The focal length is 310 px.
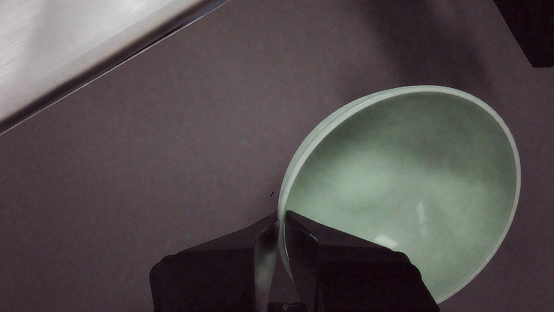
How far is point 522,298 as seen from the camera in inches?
15.41

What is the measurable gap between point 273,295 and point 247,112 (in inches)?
6.39

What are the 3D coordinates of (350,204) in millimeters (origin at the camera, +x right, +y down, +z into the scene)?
(51, 33, 213)

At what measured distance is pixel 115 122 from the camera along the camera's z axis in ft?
0.75

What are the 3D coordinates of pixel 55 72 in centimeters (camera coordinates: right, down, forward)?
(-15.2, -5.7, 21.2)

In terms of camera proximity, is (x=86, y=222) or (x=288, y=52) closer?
(x=86, y=222)

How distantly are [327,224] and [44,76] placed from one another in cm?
21.7

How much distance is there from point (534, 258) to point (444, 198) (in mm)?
310

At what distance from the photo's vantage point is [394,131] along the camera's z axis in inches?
7.74

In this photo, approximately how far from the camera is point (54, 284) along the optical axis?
0.22 meters

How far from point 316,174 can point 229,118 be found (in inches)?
3.82

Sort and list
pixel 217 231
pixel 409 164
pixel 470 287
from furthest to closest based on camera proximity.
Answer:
pixel 470 287
pixel 217 231
pixel 409 164

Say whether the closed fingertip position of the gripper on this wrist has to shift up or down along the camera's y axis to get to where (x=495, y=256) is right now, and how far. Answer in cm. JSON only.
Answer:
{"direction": "down", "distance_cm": 9.0}

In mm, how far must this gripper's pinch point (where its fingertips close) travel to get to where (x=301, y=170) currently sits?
33

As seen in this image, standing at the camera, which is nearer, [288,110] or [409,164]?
[409,164]

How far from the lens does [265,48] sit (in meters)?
0.27

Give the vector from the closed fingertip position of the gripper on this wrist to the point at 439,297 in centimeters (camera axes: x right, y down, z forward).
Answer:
(9.4, 5.2, 1.7)

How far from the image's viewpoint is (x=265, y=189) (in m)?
0.27

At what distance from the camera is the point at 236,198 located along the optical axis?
261mm

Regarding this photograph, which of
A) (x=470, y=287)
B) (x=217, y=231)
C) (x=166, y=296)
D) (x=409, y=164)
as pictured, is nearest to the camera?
(x=166, y=296)

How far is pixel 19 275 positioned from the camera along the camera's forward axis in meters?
0.21

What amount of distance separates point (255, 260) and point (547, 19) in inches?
7.28

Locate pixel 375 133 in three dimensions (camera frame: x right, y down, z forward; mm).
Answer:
(63, -14, 197)

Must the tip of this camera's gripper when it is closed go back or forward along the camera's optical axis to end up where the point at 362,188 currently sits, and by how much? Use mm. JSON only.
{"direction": "forward", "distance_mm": 44}

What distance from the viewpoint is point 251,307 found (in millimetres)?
91

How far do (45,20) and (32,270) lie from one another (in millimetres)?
171

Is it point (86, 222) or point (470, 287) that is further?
point (470, 287)
